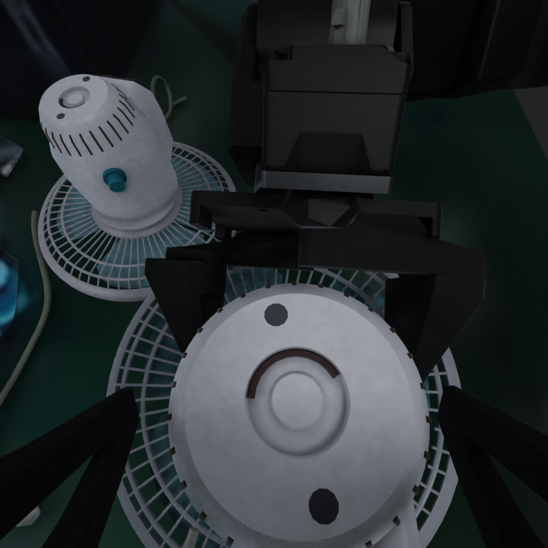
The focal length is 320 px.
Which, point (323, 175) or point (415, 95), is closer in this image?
point (323, 175)

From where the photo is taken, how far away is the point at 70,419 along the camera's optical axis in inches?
3.20

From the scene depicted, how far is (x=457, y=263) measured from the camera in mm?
121

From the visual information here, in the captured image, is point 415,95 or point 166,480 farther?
point 415,95

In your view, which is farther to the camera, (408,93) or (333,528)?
(408,93)

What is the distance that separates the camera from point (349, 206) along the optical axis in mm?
67

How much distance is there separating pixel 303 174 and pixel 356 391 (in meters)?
0.051

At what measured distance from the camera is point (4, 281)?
357mm

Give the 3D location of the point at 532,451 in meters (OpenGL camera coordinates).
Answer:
(0.054, -0.037, -0.067)

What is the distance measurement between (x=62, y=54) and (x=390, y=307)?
1.615ft

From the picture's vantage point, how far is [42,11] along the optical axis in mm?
365

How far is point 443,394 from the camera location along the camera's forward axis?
10.1 centimetres

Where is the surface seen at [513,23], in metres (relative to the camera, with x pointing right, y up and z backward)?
(0.186, 0.195, -0.249)

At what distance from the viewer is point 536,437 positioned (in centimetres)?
6.9

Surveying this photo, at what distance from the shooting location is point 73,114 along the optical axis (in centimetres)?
24.8

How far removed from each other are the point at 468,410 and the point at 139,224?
1.060 ft
